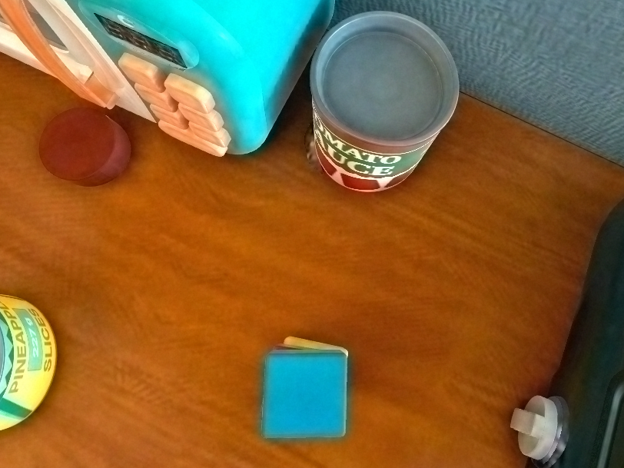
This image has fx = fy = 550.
- gripper aperture needed for the tomato sauce can seen at x=391, y=82?
- 6.5cm
- Grasp planning: width of the blue cube seen at x=302, y=394?
- 3.0cm
- Width of the dark red disc please.
- 4.6cm
- What's the camera depth reading for the tomato sauce can seen at x=391, y=82?
- 26.0cm
- Compare the depth of the blue cube seen at x=302, y=394 and the stove knob seen at x=532, y=433; which is closer to the camera?
- the blue cube
- Estimate the actual length of the tomato sauce can seen at x=391, y=82.
- 9.7cm
